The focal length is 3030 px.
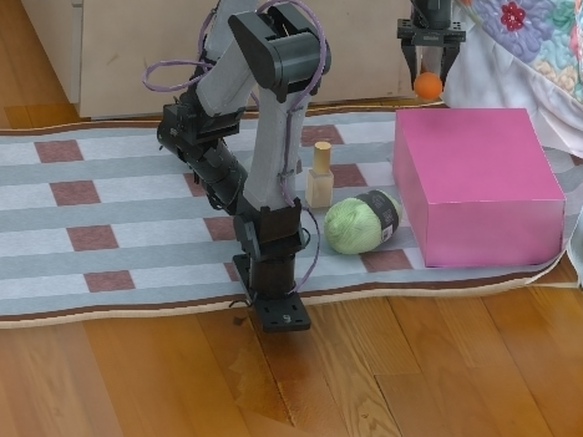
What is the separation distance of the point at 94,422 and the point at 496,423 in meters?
0.541

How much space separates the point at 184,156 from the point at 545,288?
1.838 ft

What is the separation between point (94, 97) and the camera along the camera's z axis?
4.739 metres

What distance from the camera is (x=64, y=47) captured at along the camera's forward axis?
4752 mm

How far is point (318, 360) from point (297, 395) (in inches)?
3.80

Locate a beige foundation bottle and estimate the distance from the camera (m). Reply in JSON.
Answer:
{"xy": [317, 186], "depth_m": 4.514}

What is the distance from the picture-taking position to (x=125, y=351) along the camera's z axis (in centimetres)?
417.9

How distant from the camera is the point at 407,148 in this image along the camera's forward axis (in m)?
4.512

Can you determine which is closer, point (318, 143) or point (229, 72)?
point (229, 72)

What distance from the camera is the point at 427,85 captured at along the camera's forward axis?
450.0 centimetres

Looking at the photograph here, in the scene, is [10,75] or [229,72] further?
[10,75]

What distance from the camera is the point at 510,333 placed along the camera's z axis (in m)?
4.286

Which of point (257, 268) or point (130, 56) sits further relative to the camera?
point (130, 56)

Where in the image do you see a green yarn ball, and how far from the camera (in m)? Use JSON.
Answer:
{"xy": [376, 220], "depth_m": 4.419}

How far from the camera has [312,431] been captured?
403.5 cm

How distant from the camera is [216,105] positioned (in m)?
4.223

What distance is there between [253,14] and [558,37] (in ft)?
2.545

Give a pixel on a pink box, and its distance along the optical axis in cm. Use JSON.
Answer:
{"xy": [497, 218], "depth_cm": 439.3}

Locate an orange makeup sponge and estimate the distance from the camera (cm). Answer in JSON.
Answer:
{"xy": [434, 89], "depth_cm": 450.1}

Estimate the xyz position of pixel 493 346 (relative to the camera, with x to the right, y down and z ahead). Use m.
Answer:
(0.284, 0.180, 4.251)

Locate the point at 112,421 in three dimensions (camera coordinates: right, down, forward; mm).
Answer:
(-238, 270, 4025)
